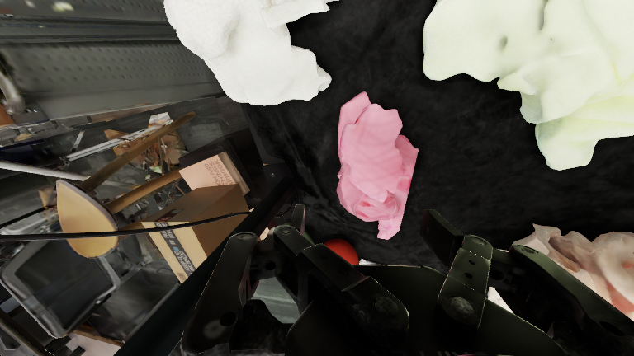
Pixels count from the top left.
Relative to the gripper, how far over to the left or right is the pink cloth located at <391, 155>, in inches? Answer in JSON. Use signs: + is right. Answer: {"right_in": 2.7}
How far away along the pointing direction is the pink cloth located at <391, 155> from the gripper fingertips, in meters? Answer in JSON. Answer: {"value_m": 0.153}
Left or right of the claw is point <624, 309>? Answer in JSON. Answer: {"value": "right"}
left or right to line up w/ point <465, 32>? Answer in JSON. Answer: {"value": "right"}
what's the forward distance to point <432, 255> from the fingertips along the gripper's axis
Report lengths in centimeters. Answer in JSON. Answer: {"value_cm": 17.4}
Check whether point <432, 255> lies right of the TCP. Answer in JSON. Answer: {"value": true}
